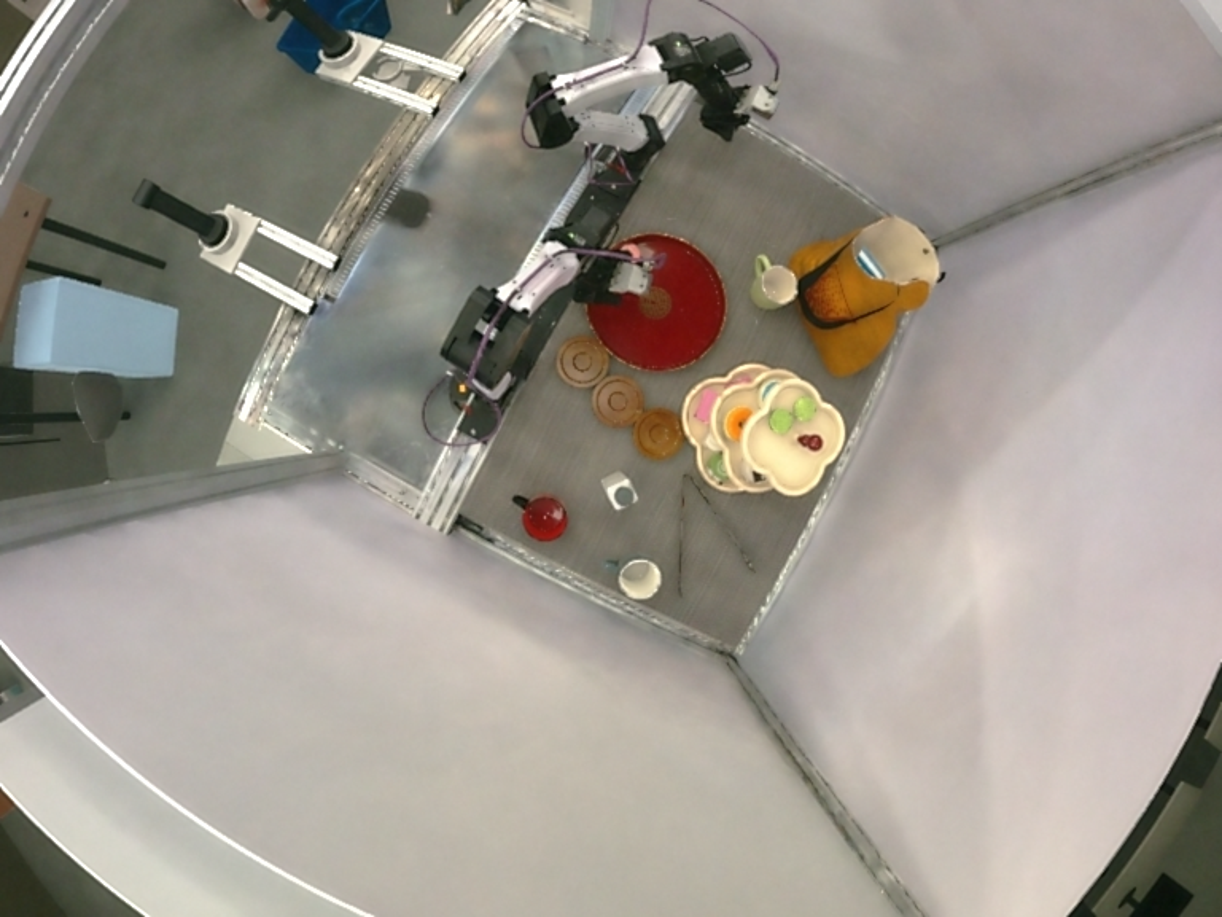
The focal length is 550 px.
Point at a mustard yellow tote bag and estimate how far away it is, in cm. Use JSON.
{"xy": [858, 316], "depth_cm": 100.6}
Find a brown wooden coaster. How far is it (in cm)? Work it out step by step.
Location: (661, 422)
Endpoints: (640, 452), (676, 415)
Apparent size = √((676 − 640)² + (452 − 415)²) = 52 px
True size ≈ 10.9 cm
Depth = focal length × true size / apparent size = 550 × 10.9 / 52 = 115.3 cm
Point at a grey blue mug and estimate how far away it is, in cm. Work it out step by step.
Location: (646, 575)
Endpoints: (622, 557), (652, 593)
Apparent size = √((652 − 622)² + (593 − 557)²) = 47 px
True size ≈ 9.7 cm
Depth = focal length × true size / apparent size = 550 × 9.7 / 47 = 113.5 cm
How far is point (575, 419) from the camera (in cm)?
115.7
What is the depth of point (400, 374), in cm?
111.7
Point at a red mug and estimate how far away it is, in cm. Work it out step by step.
Location: (548, 526)
Endpoints: (521, 517), (568, 517)
Apparent size = 568 − 521 = 47 px
True size ≈ 10.1 cm
Depth = focal length × true size / apparent size = 550 × 10.1 / 47 = 118.2 cm
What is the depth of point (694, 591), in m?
1.204
